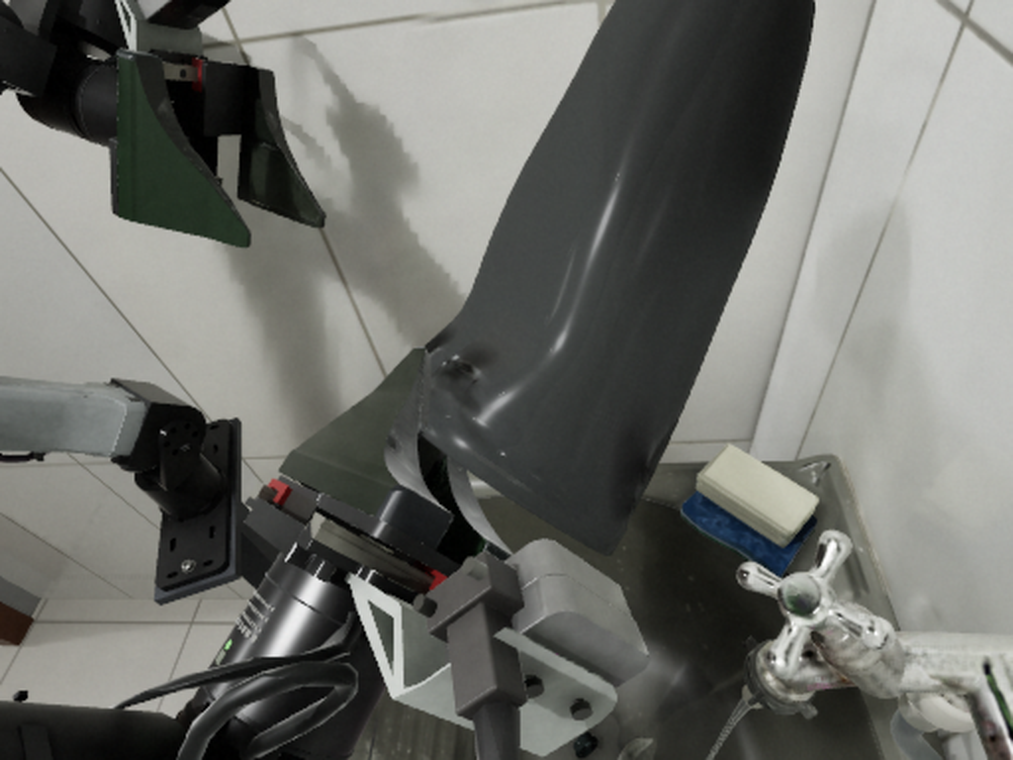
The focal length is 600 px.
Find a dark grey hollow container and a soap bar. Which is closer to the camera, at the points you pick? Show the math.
Dark grey hollow container: pixel (634, 135), depth ≈ 22.9 cm
Soap bar: pixel (774, 517), depth ≈ 52.1 cm
Comparison: 22.9 < 52.1
Closer to the camera: dark grey hollow container
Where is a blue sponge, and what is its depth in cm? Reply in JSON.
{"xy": [703, 515], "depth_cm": 55.7}
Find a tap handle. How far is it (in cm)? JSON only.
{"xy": [822, 610], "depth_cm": 21.7}
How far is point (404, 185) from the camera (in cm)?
61.7
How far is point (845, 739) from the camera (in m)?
0.48
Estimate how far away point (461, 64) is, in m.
0.53
